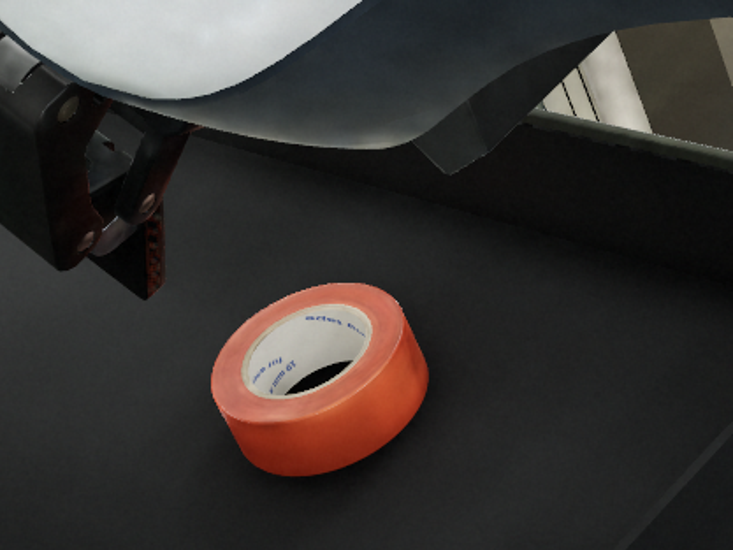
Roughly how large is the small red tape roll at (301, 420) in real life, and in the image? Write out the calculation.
Real size ~ 5.2 cm
Edges: (228, 425), (412, 333)
Apparent size = sqrt((412 - 228)**2 + (425 - 333)**2) = 206 px
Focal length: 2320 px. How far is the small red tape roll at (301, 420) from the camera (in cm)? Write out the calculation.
Depth = focal length * real size / apparent size = 2320 * 5.2 / 206 = 58.6 cm
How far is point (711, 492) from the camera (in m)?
0.47
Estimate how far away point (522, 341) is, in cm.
59.0
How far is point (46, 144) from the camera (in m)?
0.44
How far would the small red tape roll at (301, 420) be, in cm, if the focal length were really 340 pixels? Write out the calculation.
Depth = focal length * real size / apparent size = 340 * 5.2 / 206 = 8.6 cm
